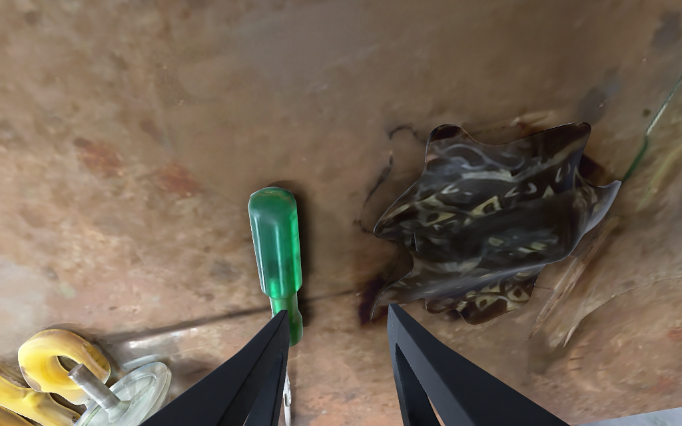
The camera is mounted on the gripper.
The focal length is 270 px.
What's the depth of the green handled screwdriver @ (284,246) in this frame?
13.4 cm

What is the Euclidean distance between the green handled screwdriver @ (284,246) and the dark patterned rag @ (458,242)?
8.4 cm

Depth to the dark patterned rag @ (458,242), please.
12.9 cm

